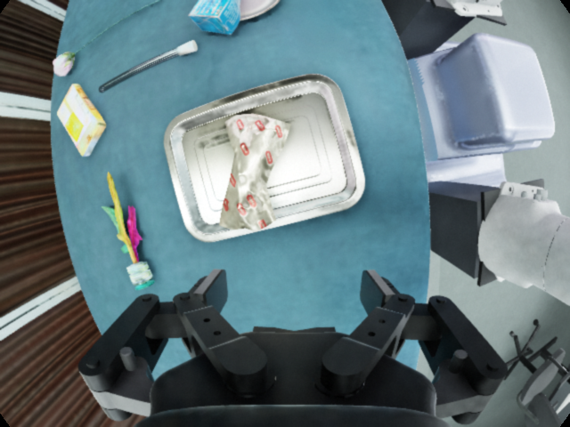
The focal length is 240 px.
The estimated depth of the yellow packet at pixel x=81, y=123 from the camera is 29.3 centimeters.
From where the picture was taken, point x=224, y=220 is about 30.0 centimeters away.
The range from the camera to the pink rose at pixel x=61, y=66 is 26.0 centimeters.
